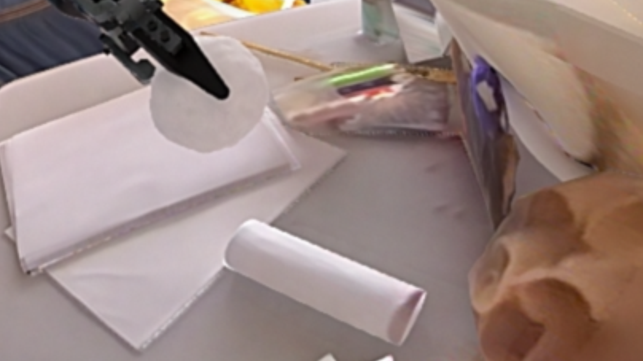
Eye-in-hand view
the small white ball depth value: 0.28 m
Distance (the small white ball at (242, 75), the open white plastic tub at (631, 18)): 0.49 m
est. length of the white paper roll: 0.13 m
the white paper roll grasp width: 0.04 m
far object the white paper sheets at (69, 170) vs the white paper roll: The white paper sheets
